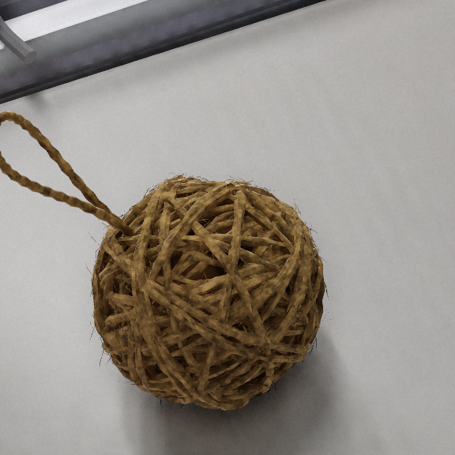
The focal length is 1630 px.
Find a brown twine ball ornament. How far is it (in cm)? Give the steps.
Position in the image: (227, 257)
Endpoints: (113, 363), (168, 179)
Size in the image = √((168 - 113)² + (363 - 179)²) = 192 px
Real size ≈ 4.4 cm
Distance = focal length × real size / size in the image = 1630 × 4.4 / 192 = 37.4 cm
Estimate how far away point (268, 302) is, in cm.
35.7
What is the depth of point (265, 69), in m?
0.456
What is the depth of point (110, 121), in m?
0.453
